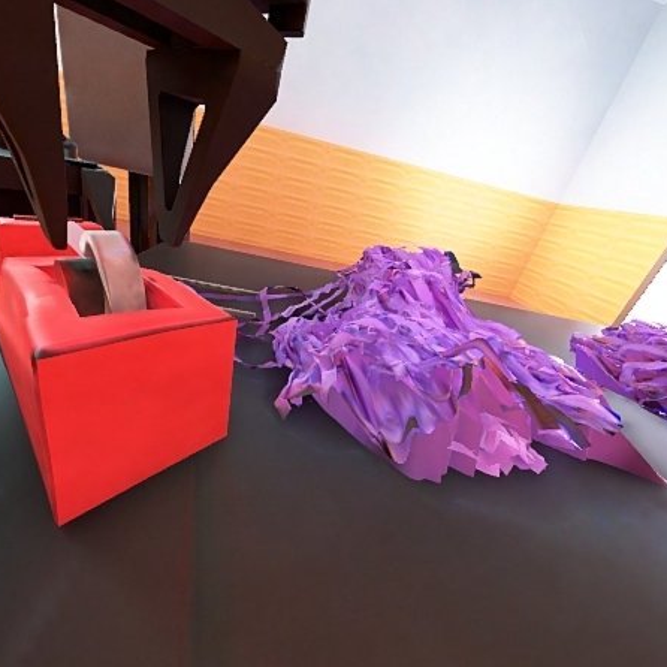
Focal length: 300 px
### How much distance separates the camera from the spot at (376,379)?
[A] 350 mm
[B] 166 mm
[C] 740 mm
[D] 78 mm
[B]

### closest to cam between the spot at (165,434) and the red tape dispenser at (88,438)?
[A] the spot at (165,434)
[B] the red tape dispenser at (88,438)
[B]

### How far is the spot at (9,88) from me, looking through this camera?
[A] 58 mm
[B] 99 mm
[A]

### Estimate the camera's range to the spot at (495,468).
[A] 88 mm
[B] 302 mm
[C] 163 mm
[C]

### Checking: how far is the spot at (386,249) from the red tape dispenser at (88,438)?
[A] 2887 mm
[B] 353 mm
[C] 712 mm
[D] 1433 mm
[B]

